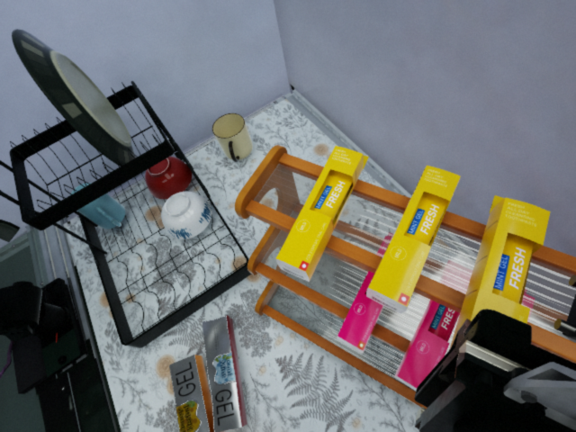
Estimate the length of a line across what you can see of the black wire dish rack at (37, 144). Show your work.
Actual size ~ 46.1 cm
Edges: (57, 123), (188, 316)
Size in the image = sqrt((188 - 57)**2 + (316 - 123)**2) = 233 px
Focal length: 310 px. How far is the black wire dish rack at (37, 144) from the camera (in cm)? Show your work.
Distance = focal length * actual size / size in the image = 310 * 46.1 / 233 = 61.3 cm
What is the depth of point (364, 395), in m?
0.530
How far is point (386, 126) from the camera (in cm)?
64.7
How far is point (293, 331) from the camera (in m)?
0.597
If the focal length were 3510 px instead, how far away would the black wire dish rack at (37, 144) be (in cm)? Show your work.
Distance = focal length * actual size / size in the image = 3510 * 46.1 / 233 = 694.5 cm
